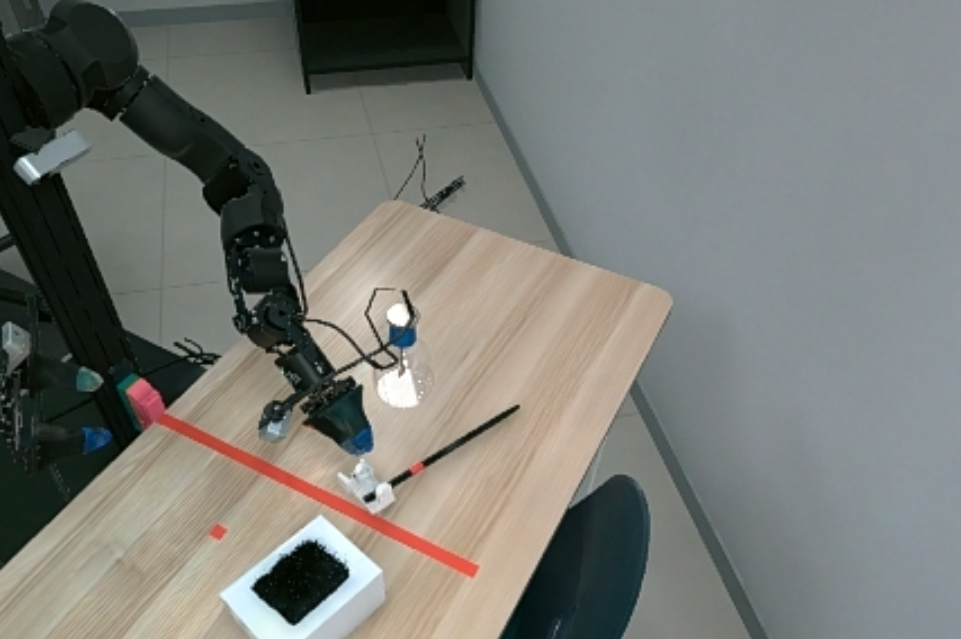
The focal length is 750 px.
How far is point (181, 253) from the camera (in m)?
2.50
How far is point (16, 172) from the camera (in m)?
0.83
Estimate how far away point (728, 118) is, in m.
1.48
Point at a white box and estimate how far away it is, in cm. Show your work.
Position in the image: (304, 637)
Opposite edges: (271, 553), (344, 636)
Apparent size = sqrt((344 - 271)^2 + (636 - 553)^2) = 111 px
True size: about 13.3 cm
Depth = focal length * true size / apparent size = 750 * 13.3 / 111 = 89.9 cm
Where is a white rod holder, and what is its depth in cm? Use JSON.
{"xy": [365, 475], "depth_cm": 102.1}
